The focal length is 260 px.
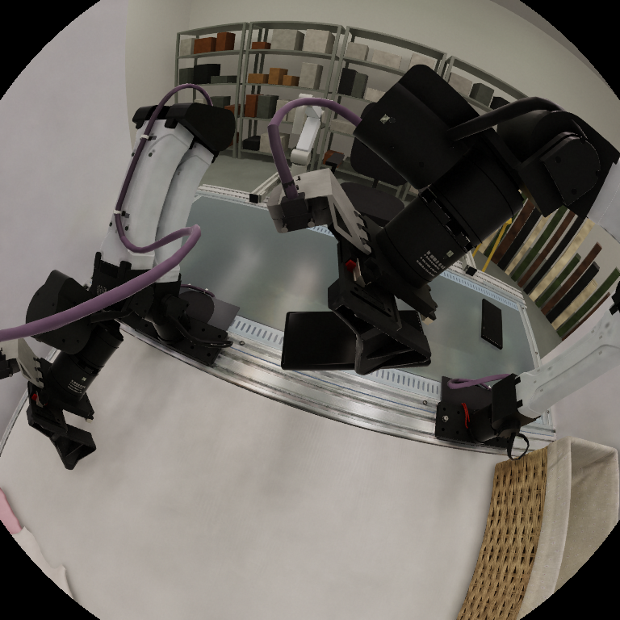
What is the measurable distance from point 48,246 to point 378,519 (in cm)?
77.8

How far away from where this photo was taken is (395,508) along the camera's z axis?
298 millimetres

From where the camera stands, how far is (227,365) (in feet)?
1.36

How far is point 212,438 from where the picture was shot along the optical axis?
333 millimetres

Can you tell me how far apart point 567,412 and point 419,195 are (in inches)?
27.53

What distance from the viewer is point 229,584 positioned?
19.4 cm

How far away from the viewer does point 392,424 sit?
0.39 m

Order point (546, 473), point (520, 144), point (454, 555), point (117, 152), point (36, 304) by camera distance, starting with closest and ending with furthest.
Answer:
point (520, 144) → point (36, 304) → point (546, 473) → point (454, 555) → point (117, 152)

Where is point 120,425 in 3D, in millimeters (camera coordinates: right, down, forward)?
(-304, 185, 307)

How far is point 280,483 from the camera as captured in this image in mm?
309

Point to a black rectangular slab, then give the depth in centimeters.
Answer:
(488, 314), 58.7 centimeters

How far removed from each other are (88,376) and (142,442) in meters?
0.15

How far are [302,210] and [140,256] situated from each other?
0.22 m

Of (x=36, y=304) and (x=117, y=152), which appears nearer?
(x=36, y=304)

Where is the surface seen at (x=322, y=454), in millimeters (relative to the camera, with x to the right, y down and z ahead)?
(19, 218, 346)

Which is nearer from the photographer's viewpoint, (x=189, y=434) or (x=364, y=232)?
(x=364, y=232)

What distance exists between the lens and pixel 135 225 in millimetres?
232

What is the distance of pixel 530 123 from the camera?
7.9 cm
